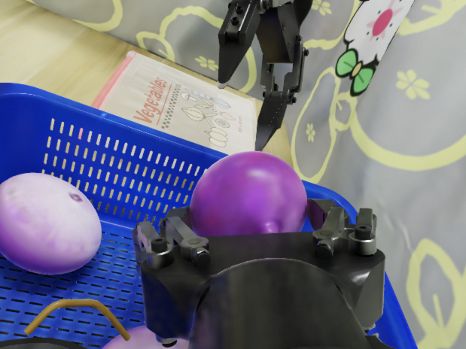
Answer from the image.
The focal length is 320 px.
**Looking at the gripper, is the blue plastic basket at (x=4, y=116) off to its left or its right?**
left

**If the hand keeps moving straight where it points, how far until the fingertips are level with the blue plastic basket in centimeters?**
2.2

